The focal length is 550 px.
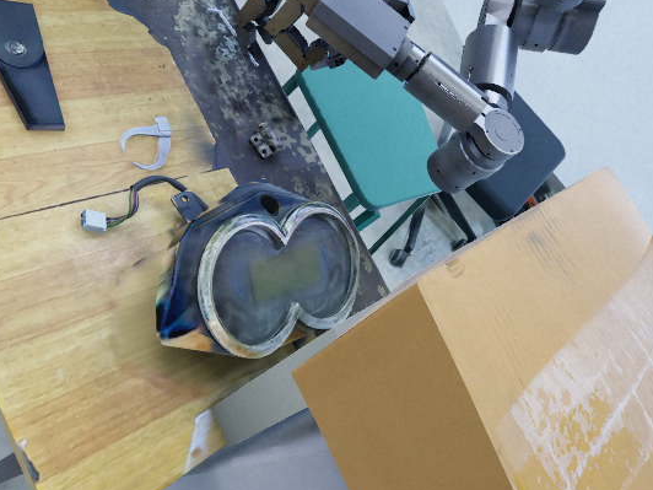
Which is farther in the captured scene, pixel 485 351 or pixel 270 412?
pixel 270 412

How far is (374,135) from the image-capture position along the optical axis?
51.11 inches

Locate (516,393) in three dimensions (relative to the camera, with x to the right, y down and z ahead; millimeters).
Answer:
(92, 73, 276)

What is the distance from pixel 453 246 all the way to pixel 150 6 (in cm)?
188.1

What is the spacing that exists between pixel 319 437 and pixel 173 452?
5.37 inches

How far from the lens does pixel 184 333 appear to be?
433mm

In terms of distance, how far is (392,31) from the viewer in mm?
656

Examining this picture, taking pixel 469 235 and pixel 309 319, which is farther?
pixel 469 235

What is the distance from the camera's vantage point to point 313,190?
2.288 feet

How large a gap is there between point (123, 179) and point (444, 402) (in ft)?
1.317

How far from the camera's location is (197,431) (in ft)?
1.559

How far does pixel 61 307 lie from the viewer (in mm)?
445

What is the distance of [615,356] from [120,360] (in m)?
0.371

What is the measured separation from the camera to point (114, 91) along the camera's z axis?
570 mm

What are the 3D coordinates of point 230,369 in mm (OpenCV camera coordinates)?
(-94, 121, 522)

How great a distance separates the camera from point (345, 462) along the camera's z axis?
0.315m

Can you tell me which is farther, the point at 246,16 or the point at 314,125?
the point at 314,125
